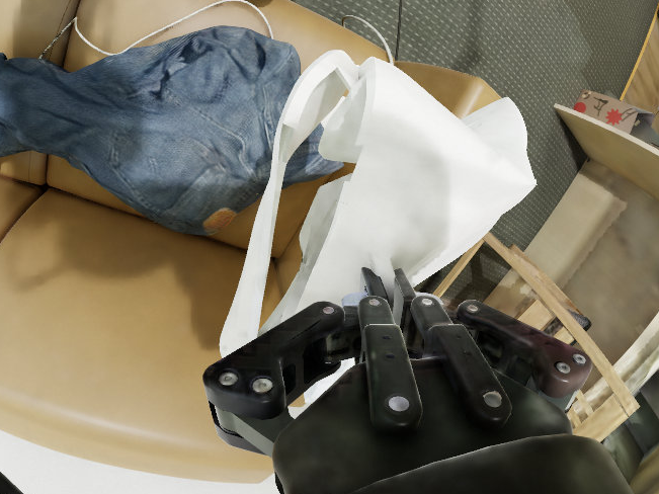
Looking through the camera, the blue denim jeans seen at x=131, y=110 is about 16 inches away.
The white cloth seen at x=480, y=164 appears at a camera distance of 6 inches.
Between the spot at pixel x=9, y=233 and the spot at pixel x=458, y=285, the one lying at greater depth is the spot at pixel x=458, y=285.
Relative to the camera, the spot at pixel x=433, y=385 sits at a depth of 3 inches.
In this image, the depth of the spot at pixel x=517, y=245 is roughly 62 inches.
Depth comparison of the spot at pixel x=64, y=195 and the spot at pixel x=285, y=454: the farther is the spot at pixel x=64, y=195.
